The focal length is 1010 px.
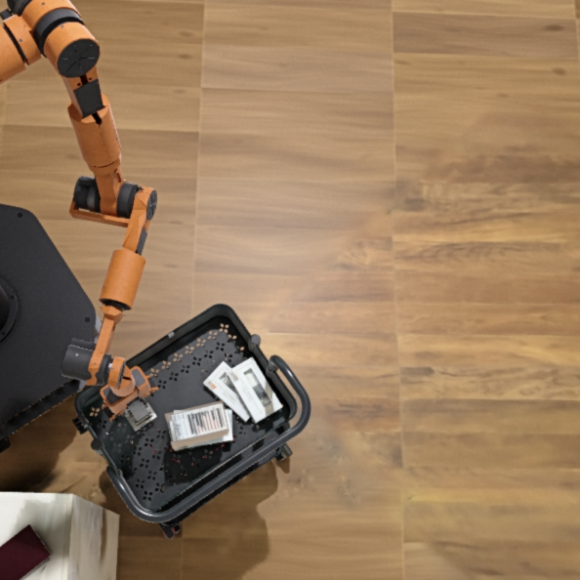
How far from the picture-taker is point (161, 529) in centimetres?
261.8

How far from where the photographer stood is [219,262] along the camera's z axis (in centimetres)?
282.2

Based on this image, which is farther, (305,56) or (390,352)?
(305,56)

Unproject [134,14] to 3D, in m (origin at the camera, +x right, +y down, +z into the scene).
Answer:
(-0.469, -0.832, 3.011)

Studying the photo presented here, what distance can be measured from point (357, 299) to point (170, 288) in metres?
0.521

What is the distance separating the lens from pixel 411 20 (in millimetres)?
3072

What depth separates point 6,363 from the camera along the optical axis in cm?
230.7

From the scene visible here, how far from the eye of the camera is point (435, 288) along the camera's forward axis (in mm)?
2847

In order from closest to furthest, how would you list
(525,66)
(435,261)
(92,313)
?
(92,313) → (435,261) → (525,66)

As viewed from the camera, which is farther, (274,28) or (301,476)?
(274,28)

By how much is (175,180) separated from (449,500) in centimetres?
116.0

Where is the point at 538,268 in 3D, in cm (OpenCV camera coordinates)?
(70.3, -6.3, 288.6)

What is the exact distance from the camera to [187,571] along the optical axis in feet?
8.514

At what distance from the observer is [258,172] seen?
9.523 ft

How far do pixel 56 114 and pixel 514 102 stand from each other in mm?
1354

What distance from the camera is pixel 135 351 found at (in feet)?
8.980

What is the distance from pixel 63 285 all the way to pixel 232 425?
597mm
